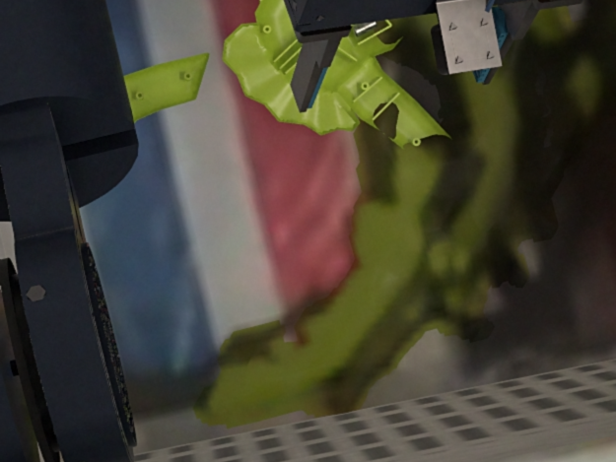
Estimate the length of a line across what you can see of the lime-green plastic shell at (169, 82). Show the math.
Actual span ≈ 3.1 cm
Edge pixels: (163, 63), (177, 105)
Span in the image = √((177 - 163)² + (105 - 63)²) = 44 px
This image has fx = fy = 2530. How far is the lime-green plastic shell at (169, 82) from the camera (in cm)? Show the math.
Depth = focal length · actual span / span in the image = 2530 · 3.1 / 44 = 178.2 cm
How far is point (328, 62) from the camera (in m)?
1.22
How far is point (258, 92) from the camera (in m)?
1.73
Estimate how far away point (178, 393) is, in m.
1.72
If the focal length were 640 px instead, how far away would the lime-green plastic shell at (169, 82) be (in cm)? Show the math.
Depth = focal length · actual span / span in the image = 640 · 3.1 / 44 = 45.1 cm
